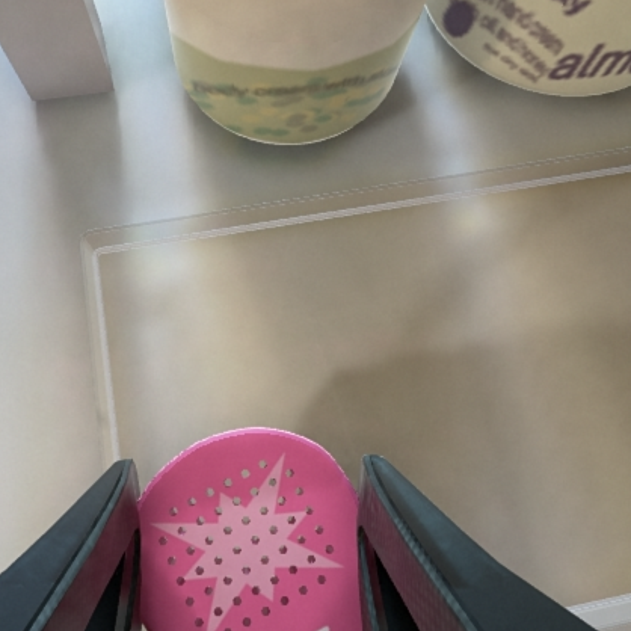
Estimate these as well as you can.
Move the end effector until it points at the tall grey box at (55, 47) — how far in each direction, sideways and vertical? 0.050 m to the left; 0.070 m up
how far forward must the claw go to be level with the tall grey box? 0.091 m
